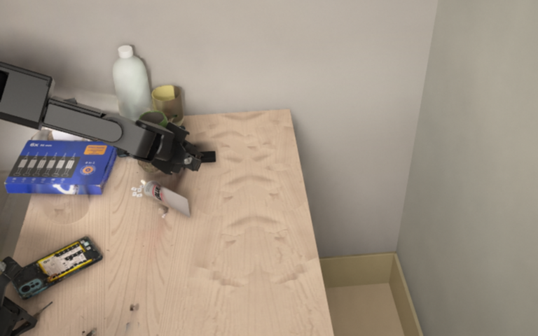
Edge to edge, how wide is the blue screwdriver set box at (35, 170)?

Around 0.22 m.

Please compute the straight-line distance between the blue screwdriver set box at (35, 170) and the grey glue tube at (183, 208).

Around 0.36 m.

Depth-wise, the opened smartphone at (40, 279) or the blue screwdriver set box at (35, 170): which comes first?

The opened smartphone.

